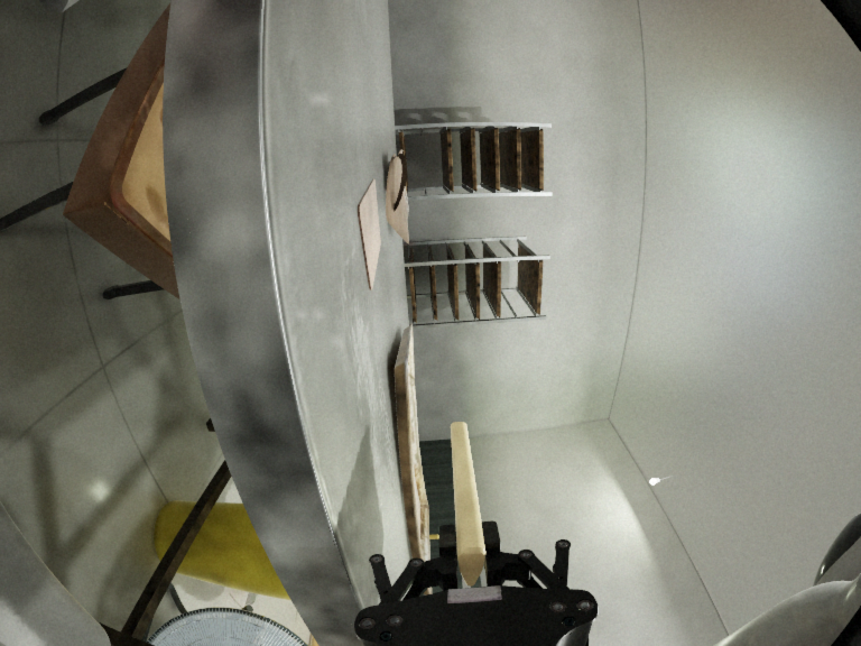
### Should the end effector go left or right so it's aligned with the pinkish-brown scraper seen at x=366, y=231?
Left.

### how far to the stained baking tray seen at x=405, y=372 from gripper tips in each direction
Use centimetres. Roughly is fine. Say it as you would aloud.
Left by six centimetres; up by one centimetre; forward by thirty centimetres.

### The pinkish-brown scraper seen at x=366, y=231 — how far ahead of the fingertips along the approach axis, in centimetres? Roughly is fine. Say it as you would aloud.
Nineteen centimetres.

